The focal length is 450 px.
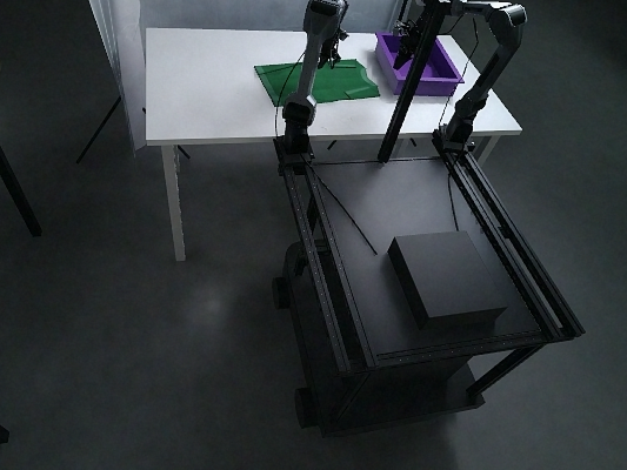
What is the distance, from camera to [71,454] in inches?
58.64

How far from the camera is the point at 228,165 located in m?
2.466

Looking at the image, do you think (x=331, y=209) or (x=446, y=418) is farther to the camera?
(x=446, y=418)

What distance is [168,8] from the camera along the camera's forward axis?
1.987m

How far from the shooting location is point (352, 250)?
131.0cm

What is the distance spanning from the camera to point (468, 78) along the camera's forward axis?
77.33 inches

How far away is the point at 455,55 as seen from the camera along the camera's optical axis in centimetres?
207.0

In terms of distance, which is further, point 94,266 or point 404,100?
point 94,266

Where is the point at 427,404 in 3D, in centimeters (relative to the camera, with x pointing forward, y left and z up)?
(155.2, -38.8, -58.0)

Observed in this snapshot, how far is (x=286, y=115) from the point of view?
4.555 feet

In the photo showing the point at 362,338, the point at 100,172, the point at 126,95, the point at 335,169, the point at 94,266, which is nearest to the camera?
the point at 362,338

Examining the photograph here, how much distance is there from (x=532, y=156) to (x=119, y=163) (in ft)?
8.254

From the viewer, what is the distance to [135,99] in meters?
2.179

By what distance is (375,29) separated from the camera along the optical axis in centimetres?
236.8

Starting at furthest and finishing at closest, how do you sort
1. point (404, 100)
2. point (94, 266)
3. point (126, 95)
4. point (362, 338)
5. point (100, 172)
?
1. point (100, 172)
2. point (126, 95)
3. point (94, 266)
4. point (404, 100)
5. point (362, 338)

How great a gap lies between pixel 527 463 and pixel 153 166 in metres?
2.168

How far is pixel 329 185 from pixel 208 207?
38.78 inches

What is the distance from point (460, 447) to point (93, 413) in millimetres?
1366

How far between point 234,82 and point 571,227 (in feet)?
6.705

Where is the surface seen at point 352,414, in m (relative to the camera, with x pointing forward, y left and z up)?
(1.488, -0.127, -0.591)

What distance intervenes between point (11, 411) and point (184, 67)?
1.393m

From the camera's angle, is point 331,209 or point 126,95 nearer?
point 331,209

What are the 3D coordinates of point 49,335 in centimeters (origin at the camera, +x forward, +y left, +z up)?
(172.2, 103.7, -39.5)
